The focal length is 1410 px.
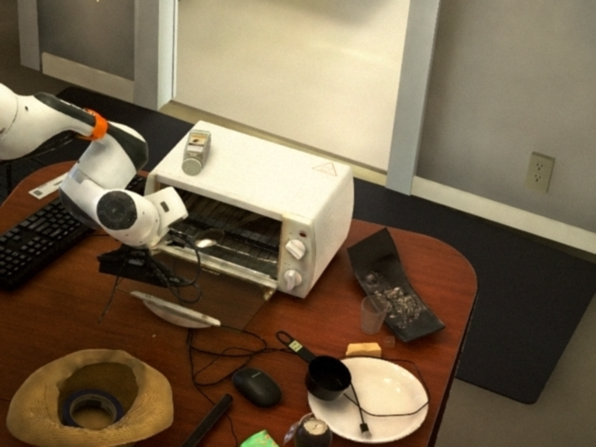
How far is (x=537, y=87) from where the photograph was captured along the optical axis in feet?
13.52

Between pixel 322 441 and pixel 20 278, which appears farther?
pixel 20 278

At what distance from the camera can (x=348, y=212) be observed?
2.88m

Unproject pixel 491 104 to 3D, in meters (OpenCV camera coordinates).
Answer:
(0.578, -0.356, 4.219)

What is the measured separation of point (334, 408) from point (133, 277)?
0.44 meters

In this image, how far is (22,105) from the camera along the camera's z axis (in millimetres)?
2314

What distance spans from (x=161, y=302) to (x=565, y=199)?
1.91m

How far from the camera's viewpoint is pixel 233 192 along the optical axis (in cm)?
274.8

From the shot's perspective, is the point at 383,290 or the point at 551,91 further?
the point at 551,91

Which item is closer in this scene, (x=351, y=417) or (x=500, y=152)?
(x=351, y=417)

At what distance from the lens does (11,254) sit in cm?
283.8

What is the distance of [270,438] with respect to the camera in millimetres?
2490

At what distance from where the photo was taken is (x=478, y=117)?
13.989 feet

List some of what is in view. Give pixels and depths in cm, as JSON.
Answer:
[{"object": "black computer mouse", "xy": [255, 386], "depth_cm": 256.9}, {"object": "metal spoon", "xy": [207, 240], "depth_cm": 282.2}, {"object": "small black measuring cup", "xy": [320, 389], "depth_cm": 253.6}, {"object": "black long rod", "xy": [220, 405], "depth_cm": 253.6}, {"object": "black tray", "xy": [375, 249], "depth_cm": 291.3}]

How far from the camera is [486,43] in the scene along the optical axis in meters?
4.12

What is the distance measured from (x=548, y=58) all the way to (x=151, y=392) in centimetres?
204.0

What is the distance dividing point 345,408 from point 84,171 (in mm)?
637

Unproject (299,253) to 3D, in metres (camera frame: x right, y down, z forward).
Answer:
(0.004, 0.057, 2.715)
